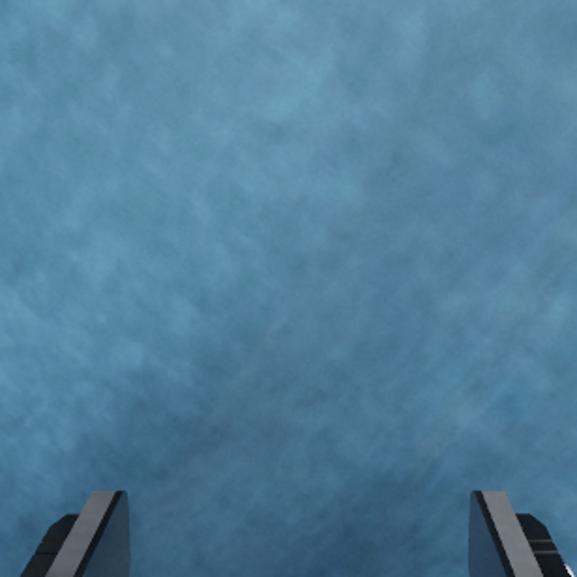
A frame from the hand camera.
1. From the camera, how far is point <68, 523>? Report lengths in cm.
Maybe 18.1cm.
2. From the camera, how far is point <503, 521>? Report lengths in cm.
Maybe 17.1cm.
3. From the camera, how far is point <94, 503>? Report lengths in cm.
Maybe 18.1cm.
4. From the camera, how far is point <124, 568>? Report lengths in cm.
Maybe 18.9cm.
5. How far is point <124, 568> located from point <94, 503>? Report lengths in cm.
Around 1.8cm.
